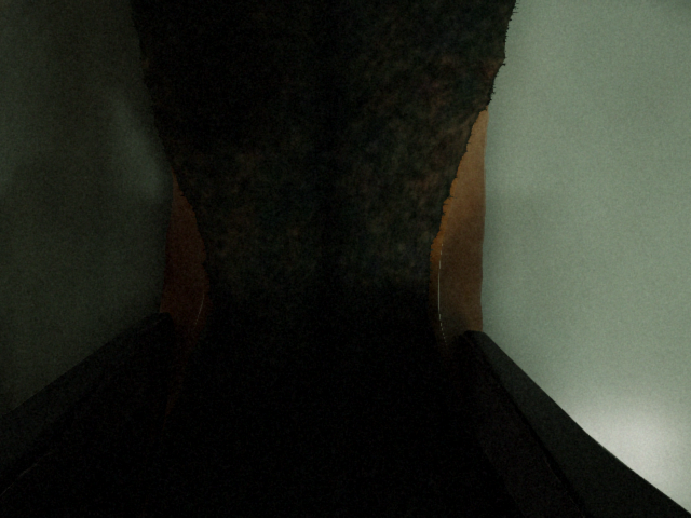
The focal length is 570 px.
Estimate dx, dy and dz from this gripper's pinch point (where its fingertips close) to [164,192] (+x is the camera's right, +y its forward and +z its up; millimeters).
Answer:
(-28, 5, 27)

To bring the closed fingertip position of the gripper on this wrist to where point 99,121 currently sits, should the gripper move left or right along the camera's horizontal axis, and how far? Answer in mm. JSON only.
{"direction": "left", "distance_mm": 39}

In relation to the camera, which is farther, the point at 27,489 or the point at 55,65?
the point at 55,65

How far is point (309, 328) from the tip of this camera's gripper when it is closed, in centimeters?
1.7

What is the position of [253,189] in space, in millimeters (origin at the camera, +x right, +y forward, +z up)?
(-12, 75, 9)

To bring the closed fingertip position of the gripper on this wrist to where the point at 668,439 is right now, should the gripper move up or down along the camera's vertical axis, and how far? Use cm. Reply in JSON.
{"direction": "down", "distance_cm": 1.8}

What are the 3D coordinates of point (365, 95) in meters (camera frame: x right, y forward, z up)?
(0.003, 0.075, 0.021)

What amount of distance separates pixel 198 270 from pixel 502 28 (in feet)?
0.18

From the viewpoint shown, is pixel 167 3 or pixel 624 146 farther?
pixel 624 146

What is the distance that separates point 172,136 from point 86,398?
0.03m

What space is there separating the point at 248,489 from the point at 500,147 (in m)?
0.07

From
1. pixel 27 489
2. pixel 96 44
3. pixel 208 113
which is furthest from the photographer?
pixel 96 44

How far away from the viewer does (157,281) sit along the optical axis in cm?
10.4

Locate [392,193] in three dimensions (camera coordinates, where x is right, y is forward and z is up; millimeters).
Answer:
(6, 77, 9)

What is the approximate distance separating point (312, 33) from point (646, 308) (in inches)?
3.01

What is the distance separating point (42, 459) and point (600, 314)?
0.300 ft

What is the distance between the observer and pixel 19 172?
10.2cm

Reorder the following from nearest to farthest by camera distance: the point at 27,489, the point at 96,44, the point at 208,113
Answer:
the point at 27,489 < the point at 208,113 < the point at 96,44

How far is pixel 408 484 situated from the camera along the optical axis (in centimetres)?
8.4

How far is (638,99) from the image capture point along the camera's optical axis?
0.10 m

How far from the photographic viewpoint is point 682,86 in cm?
10.2

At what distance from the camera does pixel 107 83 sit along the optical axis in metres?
0.10

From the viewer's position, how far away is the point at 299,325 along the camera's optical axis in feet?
0.26

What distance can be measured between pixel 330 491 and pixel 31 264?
67 millimetres

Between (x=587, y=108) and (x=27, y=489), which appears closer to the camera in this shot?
(x=27, y=489)

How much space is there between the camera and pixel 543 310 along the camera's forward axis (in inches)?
4.13

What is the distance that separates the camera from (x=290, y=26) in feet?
0.24
